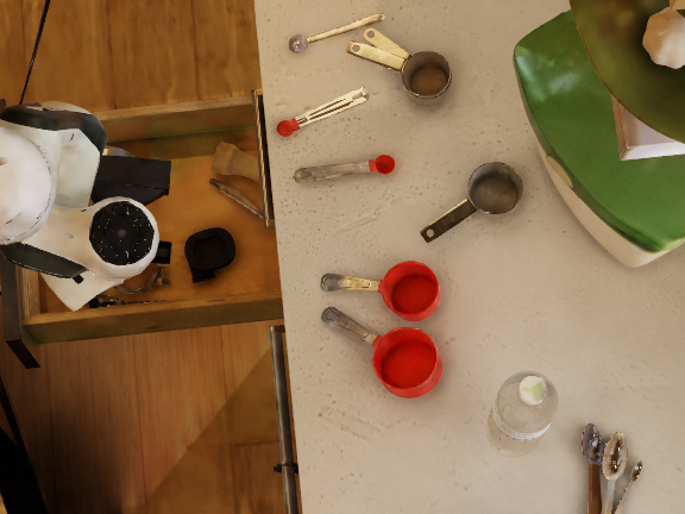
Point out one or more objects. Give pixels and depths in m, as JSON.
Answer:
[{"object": "larger red measuring cup", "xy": [401, 355], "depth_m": 2.385}, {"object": "smaller red measuring cup", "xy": [412, 292], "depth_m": 2.404}, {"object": "conical strainer", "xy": [238, 196], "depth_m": 2.748}, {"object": "black round lid", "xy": [214, 248], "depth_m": 2.735}, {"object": "smallest steel measuring cup", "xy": [419, 75], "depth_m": 2.472}, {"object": "clear water bottle", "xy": [523, 422], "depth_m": 2.202}]

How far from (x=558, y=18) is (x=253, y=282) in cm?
65.1

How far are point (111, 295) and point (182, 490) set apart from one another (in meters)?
0.629

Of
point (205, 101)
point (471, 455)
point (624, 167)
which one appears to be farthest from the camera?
point (205, 101)

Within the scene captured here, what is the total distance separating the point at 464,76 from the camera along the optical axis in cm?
247.7

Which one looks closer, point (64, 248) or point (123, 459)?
point (64, 248)

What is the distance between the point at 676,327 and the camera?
2.391 metres

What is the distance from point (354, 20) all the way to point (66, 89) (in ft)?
3.491

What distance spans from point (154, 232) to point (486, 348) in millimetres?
393

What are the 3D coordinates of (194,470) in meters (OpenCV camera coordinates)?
(-0.225, 0.325, 3.289)

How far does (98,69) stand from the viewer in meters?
3.468

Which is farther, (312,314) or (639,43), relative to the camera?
(312,314)

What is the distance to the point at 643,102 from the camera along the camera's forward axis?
1.779m

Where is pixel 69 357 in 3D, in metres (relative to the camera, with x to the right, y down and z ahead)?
(-0.422, 0.155, 3.341)

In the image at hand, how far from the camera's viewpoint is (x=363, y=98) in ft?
8.109

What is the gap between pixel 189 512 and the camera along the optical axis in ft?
10.733

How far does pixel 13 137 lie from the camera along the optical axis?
2.015 m

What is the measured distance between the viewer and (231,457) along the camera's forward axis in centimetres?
329.3
